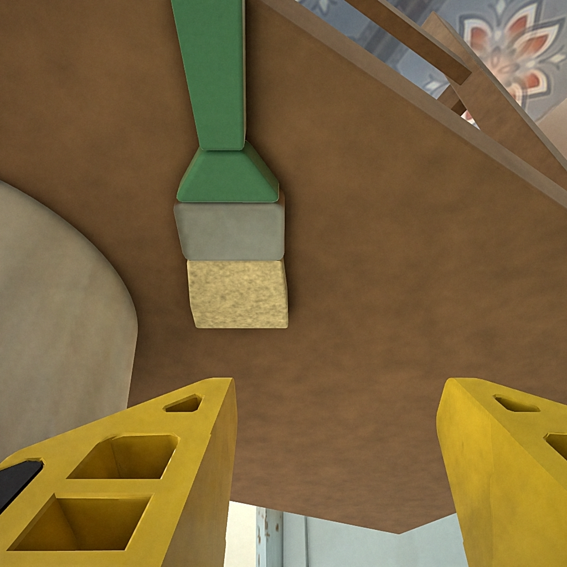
Report the point-to-point distance between the paint brush seen at (231, 257) and the spot at (125, 269). Roughly is fine.

About 5 cm.

What is the distance between the camera and the paint brush seen at (231, 257)? Roughly is fine.

About 17 cm.

What's the range from the camera to the spot at (530, 143)? Roughly is fine.

About 44 cm.

Does the spot at (114, 48) sit beyond the 30 cm mark from the camera?

No.

Of the two, the spot at (379, 424) and the spot at (125, 269), which one is farther back?

The spot at (379, 424).

Give me the direct distance from the spot at (530, 143) to the spot at (379, 424). Roughly is fine.

About 33 cm.

From this vantage point, how far off is the spot at (35, 356)? Roughly is fine.

About 14 cm.

Which sits further from the lens, the spot at (434, 250) or the spot at (32, 391)?

The spot at (434, 250).

